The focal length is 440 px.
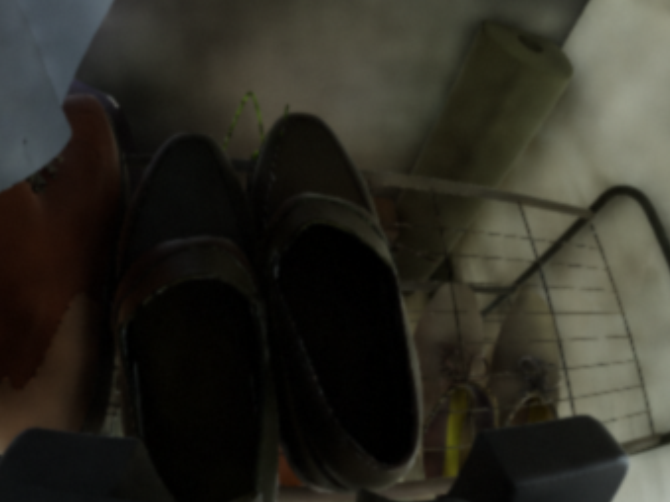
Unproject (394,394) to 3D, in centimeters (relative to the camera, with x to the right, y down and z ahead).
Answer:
(3.9, 9.3, 27.4)

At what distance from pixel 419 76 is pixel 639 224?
0.36 m

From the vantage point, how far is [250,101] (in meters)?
0.62

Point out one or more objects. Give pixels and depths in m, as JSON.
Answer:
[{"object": "rolled mat", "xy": [477, 135], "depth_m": 0.582}, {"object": "shoe rack", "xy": [582, 220], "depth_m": 0.492}, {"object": "dark loafer", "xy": [360, 429], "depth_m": 0.256}]

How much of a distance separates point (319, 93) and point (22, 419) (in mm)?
569

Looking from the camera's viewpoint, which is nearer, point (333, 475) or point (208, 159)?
point (333, 475)

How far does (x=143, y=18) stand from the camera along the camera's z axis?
1.559 feet

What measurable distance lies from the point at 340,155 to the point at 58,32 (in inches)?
11.51

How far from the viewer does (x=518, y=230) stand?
66.8 centimetres

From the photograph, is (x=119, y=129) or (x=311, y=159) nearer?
(x=311, y=159)

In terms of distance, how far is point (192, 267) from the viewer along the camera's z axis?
0.670ft

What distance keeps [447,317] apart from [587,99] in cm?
35.2

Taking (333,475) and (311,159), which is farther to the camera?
(311,159)

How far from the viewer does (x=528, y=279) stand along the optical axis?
24.85 inches

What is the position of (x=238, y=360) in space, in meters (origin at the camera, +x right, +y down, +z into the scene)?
(-0.060, 0.068, 0.264)

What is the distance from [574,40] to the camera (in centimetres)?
52.3

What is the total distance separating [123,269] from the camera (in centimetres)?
25.8

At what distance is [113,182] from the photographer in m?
0.29
